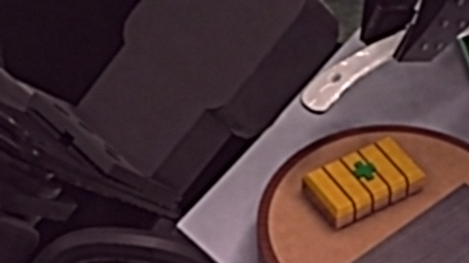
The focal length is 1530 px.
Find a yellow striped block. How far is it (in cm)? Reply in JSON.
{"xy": [326, 186], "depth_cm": 76.2}
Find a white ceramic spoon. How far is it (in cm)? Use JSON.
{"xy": [370, 58], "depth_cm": 76.6}
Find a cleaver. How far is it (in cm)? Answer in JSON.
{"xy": [464, 259], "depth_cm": 75.4}
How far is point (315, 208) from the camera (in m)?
0.773
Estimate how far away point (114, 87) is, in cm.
46.6
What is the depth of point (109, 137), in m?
0.462
